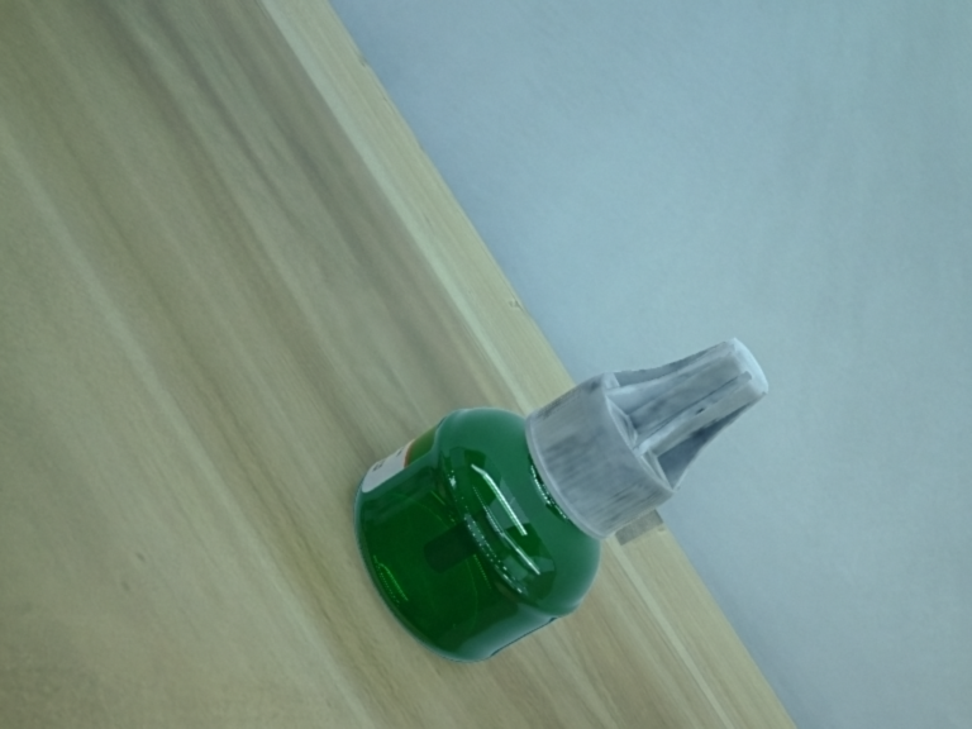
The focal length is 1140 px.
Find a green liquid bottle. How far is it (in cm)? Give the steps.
Pixel: (468, 534)
Opposite edges: (411, 441), (530, 634)
Size in pixels = sqrt((530 - 411)^2 + (634 - 441)^2) = 227 px
Physical size ≈ 4.3 cm
Distance = focal length * physical size / size in pixels = 1140 * 4.3 / 227 = 21.6 cm
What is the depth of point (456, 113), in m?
0.389
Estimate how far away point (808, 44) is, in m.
0.348
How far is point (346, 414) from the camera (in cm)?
24.3
